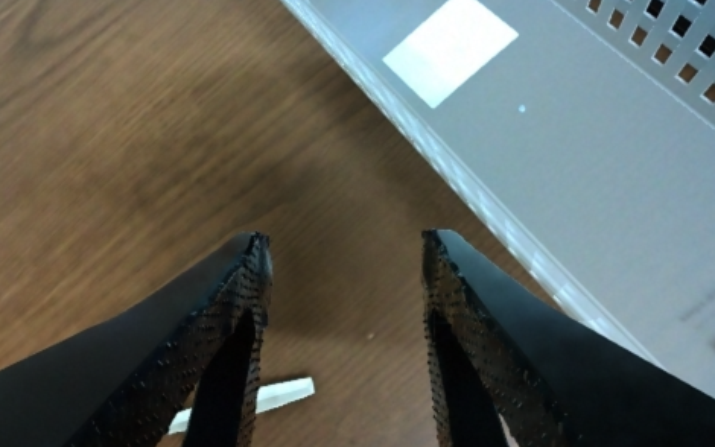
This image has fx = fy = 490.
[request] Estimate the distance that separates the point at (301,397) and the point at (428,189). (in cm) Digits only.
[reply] 12.0
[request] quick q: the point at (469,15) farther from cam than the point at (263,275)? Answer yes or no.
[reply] yes
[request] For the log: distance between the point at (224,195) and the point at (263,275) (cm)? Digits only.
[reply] 20.6
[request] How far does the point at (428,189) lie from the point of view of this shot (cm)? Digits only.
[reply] 25.1
